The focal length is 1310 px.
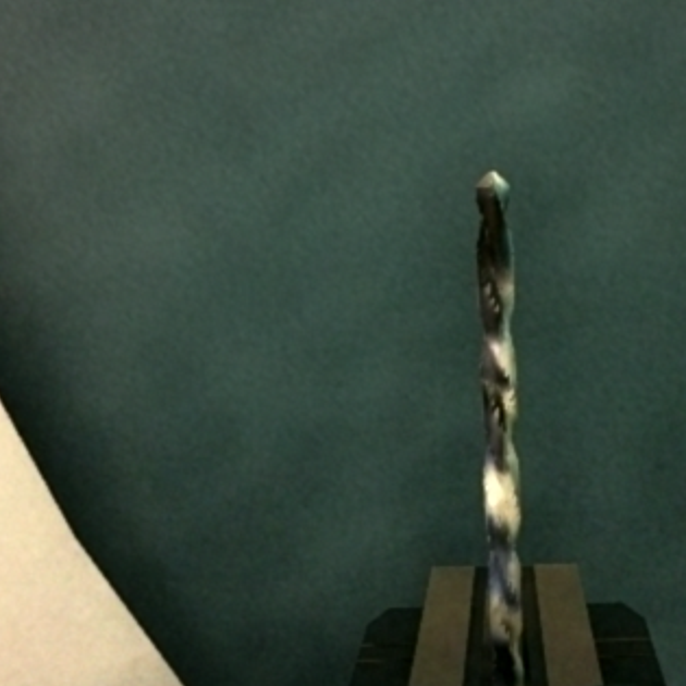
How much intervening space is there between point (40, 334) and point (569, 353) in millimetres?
74

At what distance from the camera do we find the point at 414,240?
18.0cm

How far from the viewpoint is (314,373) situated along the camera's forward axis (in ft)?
0.61

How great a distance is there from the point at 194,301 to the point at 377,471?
35 millimetres

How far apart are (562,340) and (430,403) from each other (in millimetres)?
21

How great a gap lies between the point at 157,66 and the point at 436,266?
0.05 metres

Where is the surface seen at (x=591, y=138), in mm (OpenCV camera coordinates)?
(33, -27, 175)

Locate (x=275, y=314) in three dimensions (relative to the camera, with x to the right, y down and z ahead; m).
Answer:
(-0.009, -0.004, 0.184)

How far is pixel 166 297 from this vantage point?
0.610ft

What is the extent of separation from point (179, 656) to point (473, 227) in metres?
0.08

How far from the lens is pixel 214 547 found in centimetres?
19.2

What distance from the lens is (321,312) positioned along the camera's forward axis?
0.602ft

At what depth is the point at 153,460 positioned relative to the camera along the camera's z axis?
0.19 m

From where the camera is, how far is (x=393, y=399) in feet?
0.60

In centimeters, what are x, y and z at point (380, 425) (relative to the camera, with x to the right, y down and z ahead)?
(0.5, 1.2, 18.5)

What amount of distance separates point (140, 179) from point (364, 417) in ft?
0.15

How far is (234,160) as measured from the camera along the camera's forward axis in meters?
0.18

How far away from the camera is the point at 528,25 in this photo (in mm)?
173
